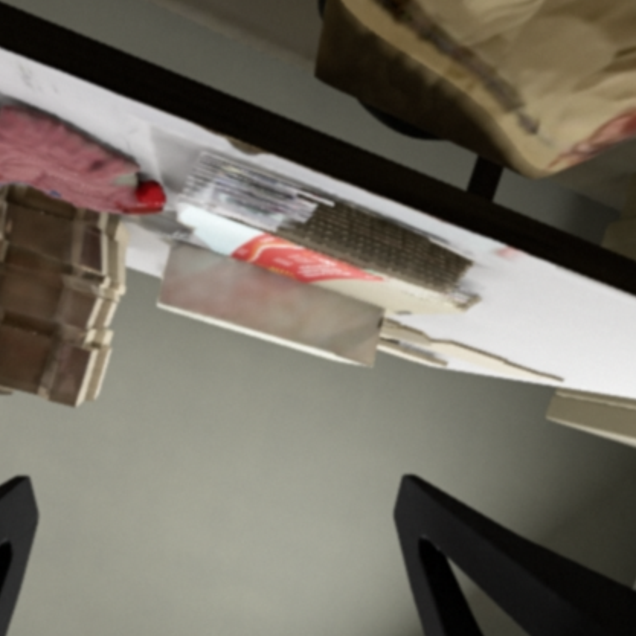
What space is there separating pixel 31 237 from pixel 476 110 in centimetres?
45.9

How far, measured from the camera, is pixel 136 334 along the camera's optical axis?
1585mm

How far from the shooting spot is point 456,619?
9.5cm

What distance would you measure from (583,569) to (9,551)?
0.106 meters

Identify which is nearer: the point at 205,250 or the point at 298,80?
the point at 205,250

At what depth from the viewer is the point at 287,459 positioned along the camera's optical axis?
1.768m

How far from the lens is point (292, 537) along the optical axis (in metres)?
1.770

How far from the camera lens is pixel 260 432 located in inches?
68.22

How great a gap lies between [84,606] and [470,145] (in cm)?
189.3

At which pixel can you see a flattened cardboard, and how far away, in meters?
(415, 334), 0.821 meters

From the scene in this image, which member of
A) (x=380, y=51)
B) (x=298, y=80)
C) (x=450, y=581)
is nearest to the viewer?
(x=450, y=581)

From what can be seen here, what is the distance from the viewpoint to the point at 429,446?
1.975 m

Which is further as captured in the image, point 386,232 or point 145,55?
point 145,55

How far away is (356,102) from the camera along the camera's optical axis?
1.877 meters

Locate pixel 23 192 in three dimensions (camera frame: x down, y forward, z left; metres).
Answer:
(-0.140, 0.510, 0.341)

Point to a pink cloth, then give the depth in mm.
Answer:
[46, 154], 332 mm

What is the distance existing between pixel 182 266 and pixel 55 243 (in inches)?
6.32

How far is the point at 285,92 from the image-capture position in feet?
5.863

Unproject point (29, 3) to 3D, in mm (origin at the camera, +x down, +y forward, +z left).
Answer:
(-987, 1501, 935)
